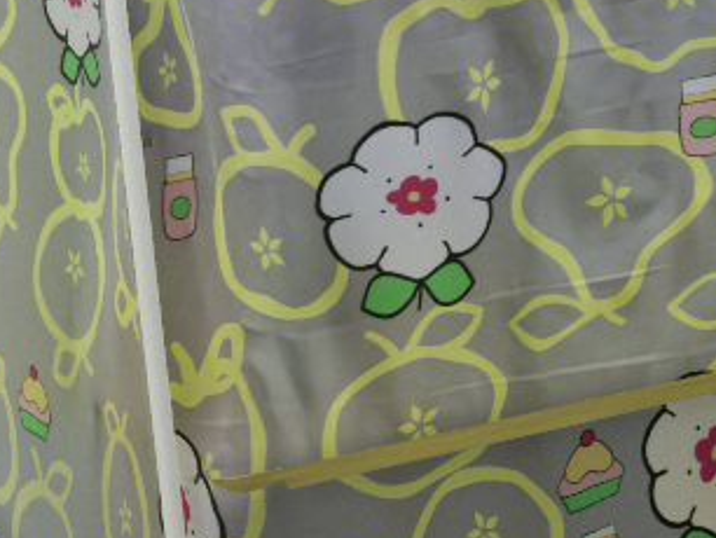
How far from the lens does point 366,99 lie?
4040mm

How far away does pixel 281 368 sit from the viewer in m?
4.083

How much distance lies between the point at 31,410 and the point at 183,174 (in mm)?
406

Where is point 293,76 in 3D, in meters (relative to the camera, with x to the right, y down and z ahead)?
(-0.055, -0.165, 4.001)

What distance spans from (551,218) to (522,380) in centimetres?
15.0

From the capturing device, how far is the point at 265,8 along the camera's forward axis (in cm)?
398.0

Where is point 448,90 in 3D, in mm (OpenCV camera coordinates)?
(78, -156, 4075)

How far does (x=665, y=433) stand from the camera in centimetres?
429.3

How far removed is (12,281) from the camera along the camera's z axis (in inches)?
173.49

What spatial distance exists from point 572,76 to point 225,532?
1.670ft

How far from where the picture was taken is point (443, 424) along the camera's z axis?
13.701ft

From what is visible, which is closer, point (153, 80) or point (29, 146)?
point (153, 80)

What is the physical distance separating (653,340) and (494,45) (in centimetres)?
34.1

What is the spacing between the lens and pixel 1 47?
4.374 metres

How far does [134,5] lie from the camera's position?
4071 mm

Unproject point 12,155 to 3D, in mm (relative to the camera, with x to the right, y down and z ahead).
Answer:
(-323, -106, 4382)

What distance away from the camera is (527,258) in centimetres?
417.2

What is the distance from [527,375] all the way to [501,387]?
0.091 feet

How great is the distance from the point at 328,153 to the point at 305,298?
130 mm
